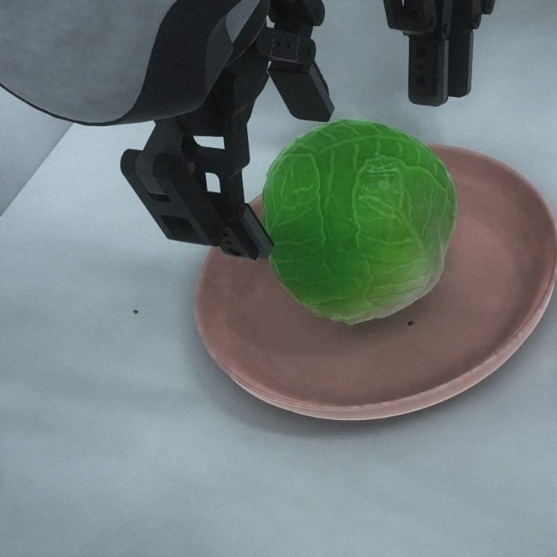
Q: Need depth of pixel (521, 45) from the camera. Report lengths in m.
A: 1.04
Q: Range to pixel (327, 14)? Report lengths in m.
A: 1.12
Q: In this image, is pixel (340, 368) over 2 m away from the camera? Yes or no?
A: no
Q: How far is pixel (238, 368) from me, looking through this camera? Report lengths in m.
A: 0.87
